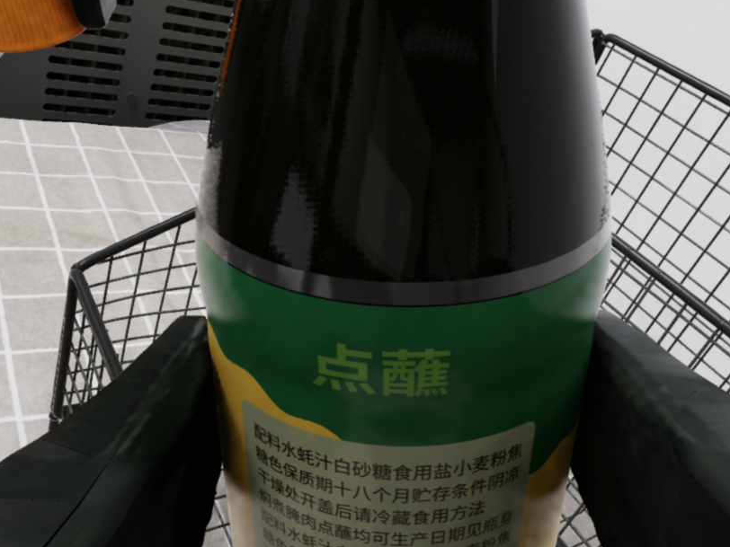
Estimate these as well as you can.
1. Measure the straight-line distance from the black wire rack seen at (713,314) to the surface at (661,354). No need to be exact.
Around 14 centimetres.
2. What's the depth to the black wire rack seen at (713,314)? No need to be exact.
Around 22 centimetres.
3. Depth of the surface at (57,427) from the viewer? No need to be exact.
Around 8 centimetres.
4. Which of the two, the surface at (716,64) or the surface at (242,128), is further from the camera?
The surface at (716,64).
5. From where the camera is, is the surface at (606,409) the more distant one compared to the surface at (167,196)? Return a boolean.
False
